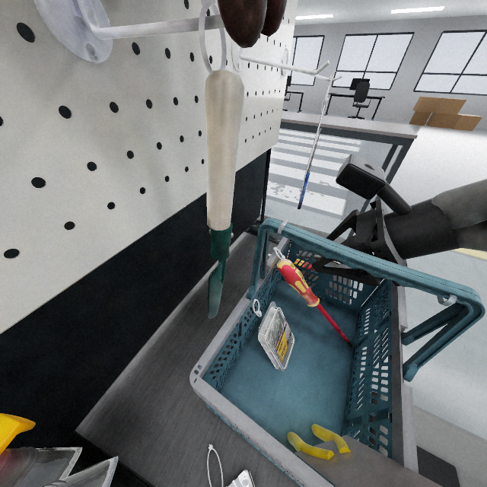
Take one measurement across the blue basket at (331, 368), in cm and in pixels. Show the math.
Real size ~ 19.0 cm
Edges: (283, 471), (374, 256)
Size in the image = sqrt((374 - 283)**2 + (471 - 256)**2) = 233 px
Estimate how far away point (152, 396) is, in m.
0.294
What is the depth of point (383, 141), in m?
0.976
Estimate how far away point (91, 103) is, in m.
0.111
